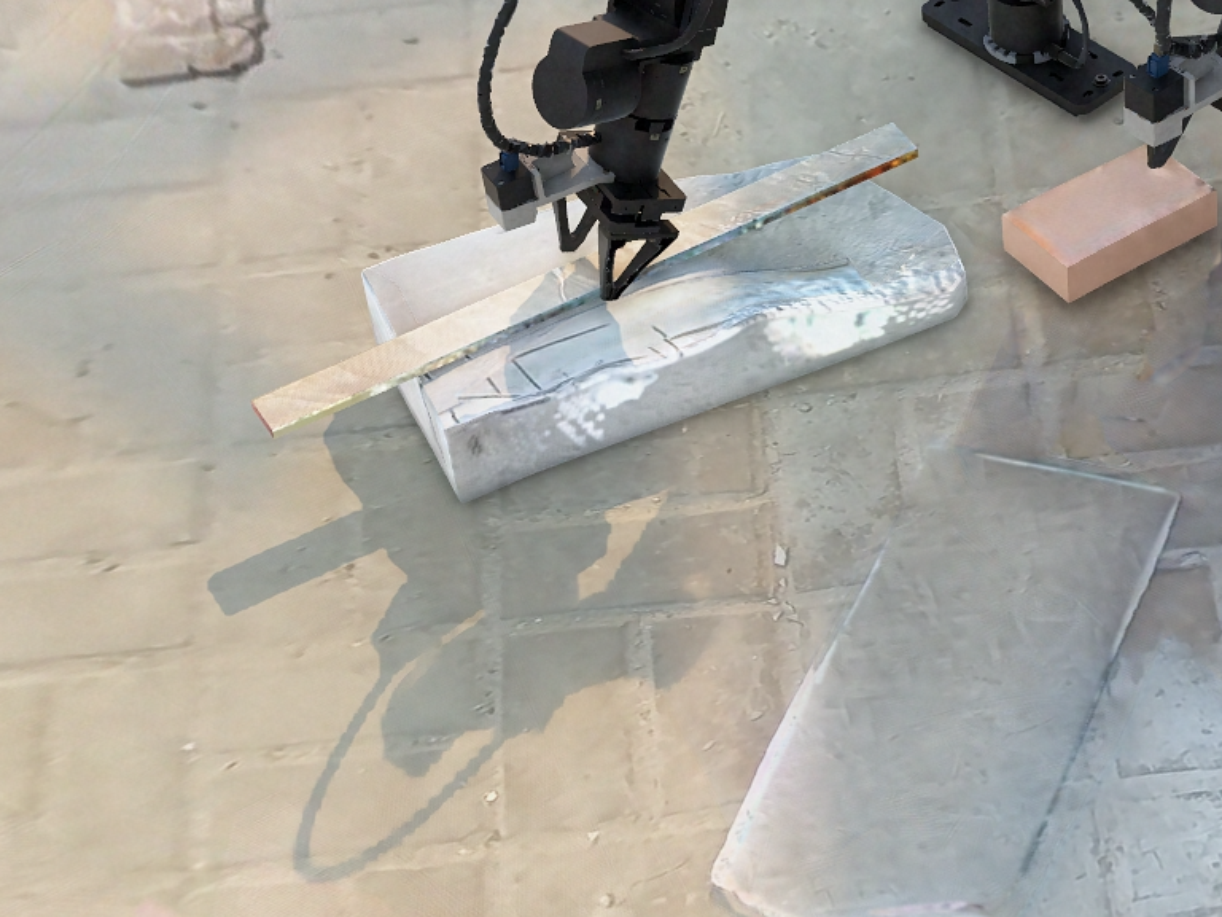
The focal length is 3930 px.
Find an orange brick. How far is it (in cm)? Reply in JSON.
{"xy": [1078, 220], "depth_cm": 308.9}
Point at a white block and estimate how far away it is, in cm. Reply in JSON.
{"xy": [677, 360], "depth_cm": 299.9}
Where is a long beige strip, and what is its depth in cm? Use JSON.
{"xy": [465, 339], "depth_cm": 299.5}
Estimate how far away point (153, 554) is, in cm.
298.2
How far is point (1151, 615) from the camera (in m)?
2.852
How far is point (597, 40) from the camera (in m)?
2.861
